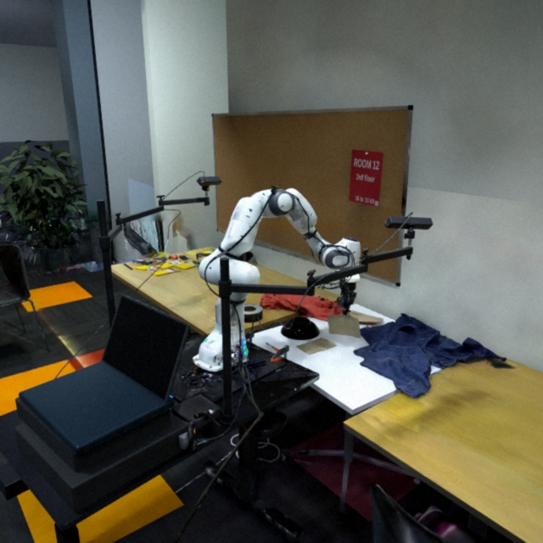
lens-to-pixel <360, 494> distance (m) = 2.36
the blue cloth near <403, 338> depth value (m) = 2.30
the brown paper near <336, 324> vs the laptop near <140, 352> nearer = laptop
pixel <528, 378> z-depth (m) = 1.99
spatial distance the brown paper near <336, 324> to the laptop near <140, 352> (m) = 1.05
pixel <484, 247> depth value (m) = 2.14
